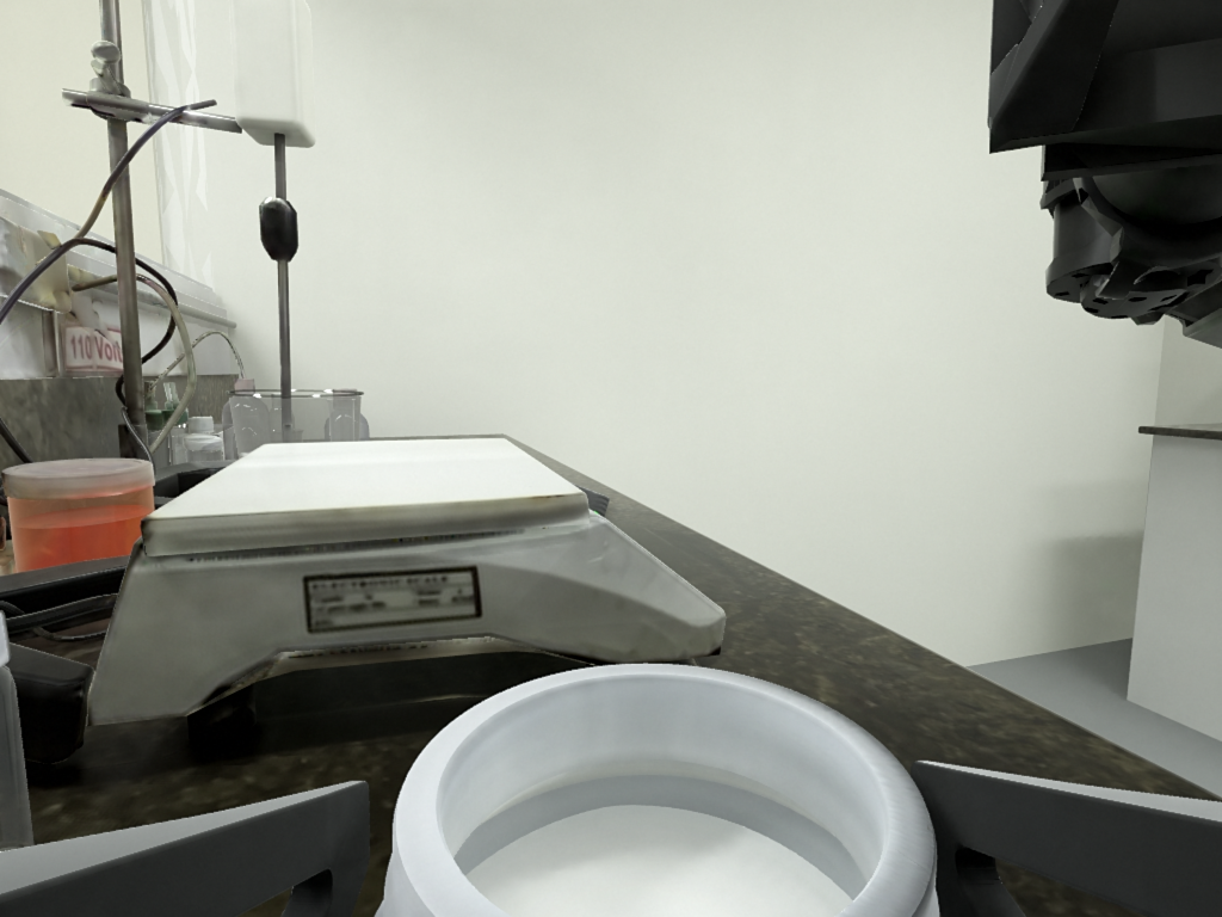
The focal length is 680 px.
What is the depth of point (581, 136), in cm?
183.1
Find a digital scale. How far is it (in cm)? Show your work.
Location: (409, 605)
Endpoints: (102, 644), (721, 607)
Size in pixels = √((721 - 102)² + (644 - 607)²) = 620 px
True size ≈ 27.1 cm
Distance = focal length × true size / size in pixels = 680 × 27.1 / 620 = 29.7 cm
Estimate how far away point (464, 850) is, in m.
0.126
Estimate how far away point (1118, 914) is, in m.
0.208
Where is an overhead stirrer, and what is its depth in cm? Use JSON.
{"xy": [263, 43], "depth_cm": 67.3}
